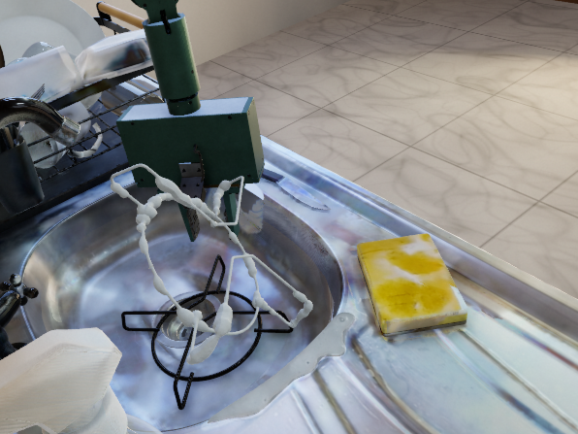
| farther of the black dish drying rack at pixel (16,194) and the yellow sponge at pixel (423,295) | The black dish drying rack |
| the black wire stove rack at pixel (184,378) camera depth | 61 centimeters |
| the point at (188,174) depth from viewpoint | 62 centimeters |
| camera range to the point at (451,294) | 52 centimeters |
